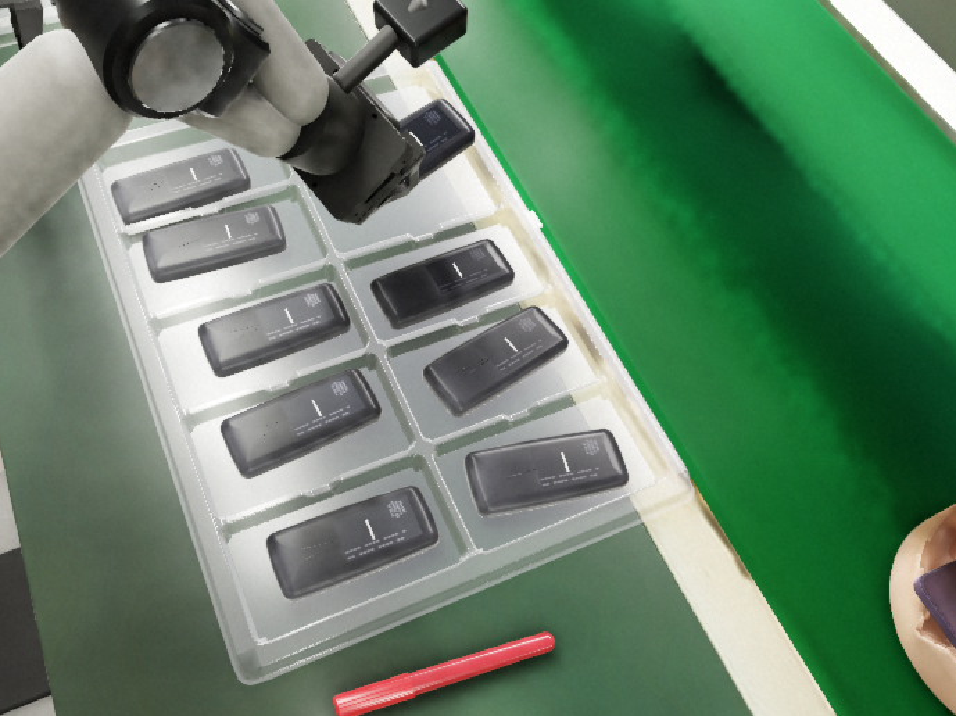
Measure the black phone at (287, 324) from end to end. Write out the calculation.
Real size ≈ 10.9 cm
Endpoints: (204, 353), (344, 306)
Apparent size = √((344 - 204)² + (353 - 306)²) = 148 px
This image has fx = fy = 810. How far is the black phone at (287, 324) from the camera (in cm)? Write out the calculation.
Depth = focal length × real size / apparent size = 810 × 10.9 / 148 = 59.7 cm
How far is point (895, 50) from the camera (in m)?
0.789
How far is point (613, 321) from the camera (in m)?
0.639
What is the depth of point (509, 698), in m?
0.501
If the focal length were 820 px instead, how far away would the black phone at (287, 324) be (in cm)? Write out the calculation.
Depth = focal length × real size / apparent size = 820 × 10.9 / 148 = 60.4 cm
